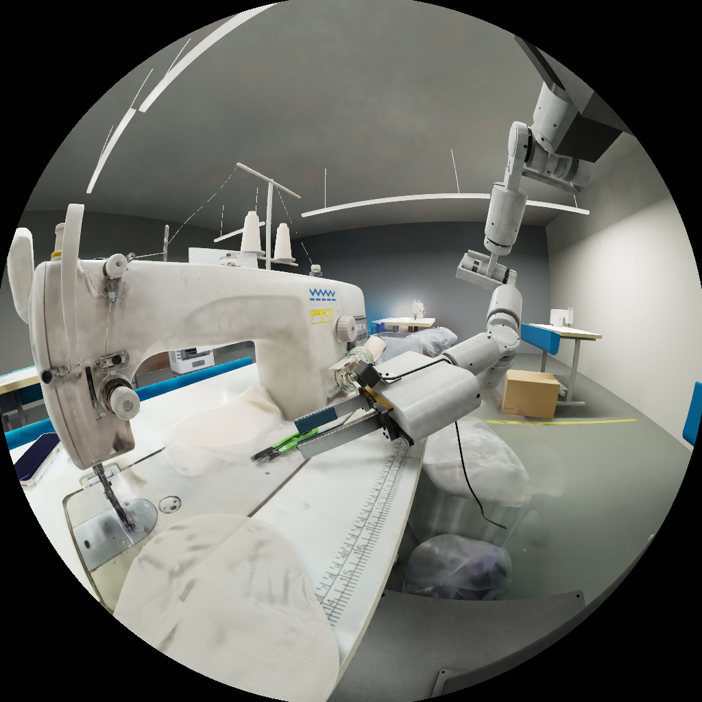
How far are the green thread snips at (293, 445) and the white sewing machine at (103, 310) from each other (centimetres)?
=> 24.5 cm
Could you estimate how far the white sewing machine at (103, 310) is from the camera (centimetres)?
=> 10.1 cm
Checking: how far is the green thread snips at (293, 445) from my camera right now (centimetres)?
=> 27.9 cm
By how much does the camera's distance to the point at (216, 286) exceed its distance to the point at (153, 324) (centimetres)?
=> 5.2 cm
